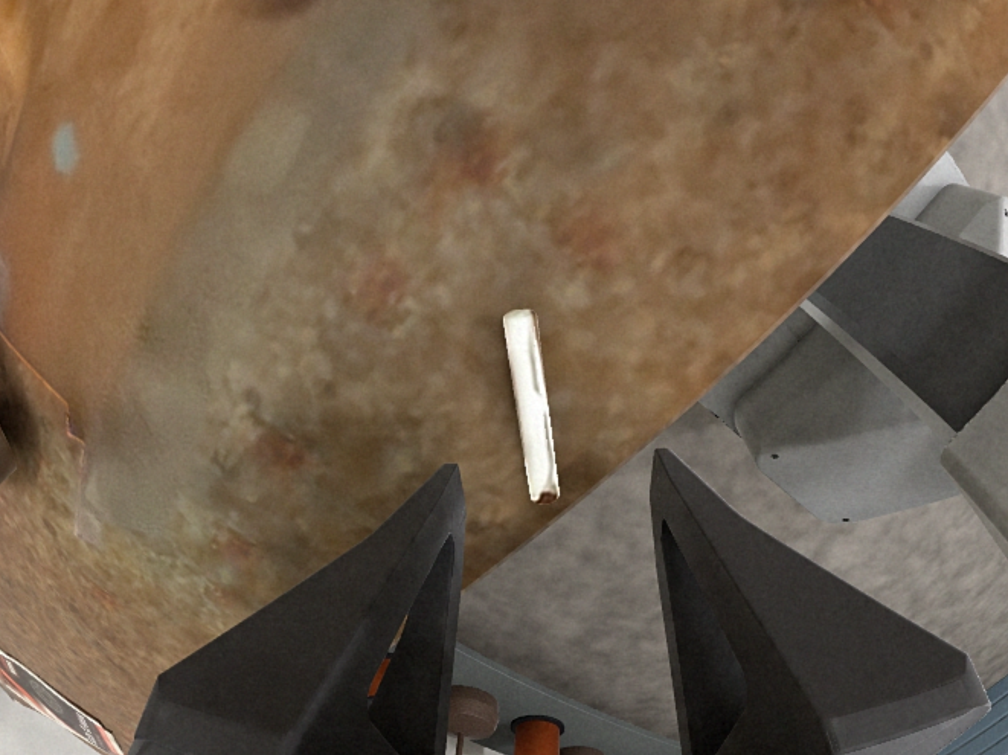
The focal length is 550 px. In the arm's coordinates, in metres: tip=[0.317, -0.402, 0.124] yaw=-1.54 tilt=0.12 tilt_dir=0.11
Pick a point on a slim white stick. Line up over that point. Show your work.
Slim white stick: pixel (534, 432)
Where the gripper would land: (557, 418)
Gap right in the image: about -0.005 m
Gap up in the image: about 0.000 m
Image right, in the arm's axes = (cos(yaw), sin(yaw)) = (cos(-1.54), sin(-1.54)) = (0.031, -1.000)
Image up, in the arm's axes = (-sin(yaw), cos(yaw)) = (1.000, 0.031)
Move = gap right * image right + gap up * image up = -0.005 * (0.031, -1.000) + 0.000 * (1.000, 0.031) = (0.000, 0.005) m
Target = tip + move = (0.317, -0.402) + (0.000, 0.005) = (0.317, -0.397) m
Length of the move = sqrt(0.000^2 + 0.005^2) = 0.005 m
Lined up before the move (within 0.02 m)? 0.005 < 0.02, so yes
